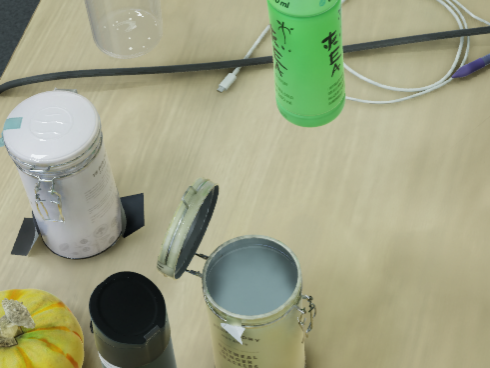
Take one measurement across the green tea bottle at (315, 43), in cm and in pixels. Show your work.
True size ~ 6.3 cm
Edge pixels: (272, 45), (342, 42)
Size in pixels = sqrt((342 - 272)**2 + (45 - 42)**2) = 70 px
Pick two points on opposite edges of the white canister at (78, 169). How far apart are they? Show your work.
True size ~ 8.9 cm
Edge pixels: (25, 193), (107, 156)
Size in pixels = sqrt((107 - 25)**2 + (193 - 156)**2) = 90 px
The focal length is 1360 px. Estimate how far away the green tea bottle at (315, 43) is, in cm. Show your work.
Depth = focal length * true size / size in pixels = 1360 * 6.3 / 70 = 122.4 cm
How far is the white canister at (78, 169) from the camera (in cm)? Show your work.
Depth = focal length * true size / size in pixels = 1360 * 8.9 / 90 = 134.5 cm
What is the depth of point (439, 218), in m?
1.452
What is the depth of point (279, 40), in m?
1.212
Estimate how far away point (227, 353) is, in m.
1.260
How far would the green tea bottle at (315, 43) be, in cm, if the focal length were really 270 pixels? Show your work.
Depth = focal length * true size / size in pixels = 270 * 6.3 / 70 = 24.3 cm
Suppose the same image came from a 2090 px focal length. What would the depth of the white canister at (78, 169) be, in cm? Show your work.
Depth = focal length * true size / size in pixels = 2090 * 8.9 / 90 = 206.7 cm
